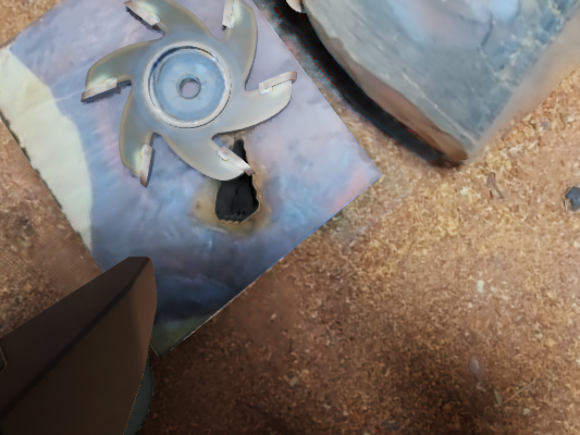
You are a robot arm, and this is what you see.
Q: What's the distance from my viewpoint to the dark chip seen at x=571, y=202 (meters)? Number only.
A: 0.455
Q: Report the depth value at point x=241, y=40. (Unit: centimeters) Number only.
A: 24.0
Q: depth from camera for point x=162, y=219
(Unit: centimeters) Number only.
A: 24.6
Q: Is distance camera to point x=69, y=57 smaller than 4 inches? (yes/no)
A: No.
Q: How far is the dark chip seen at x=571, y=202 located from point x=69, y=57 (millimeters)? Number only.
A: 357
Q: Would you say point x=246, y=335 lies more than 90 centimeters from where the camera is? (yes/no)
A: No.
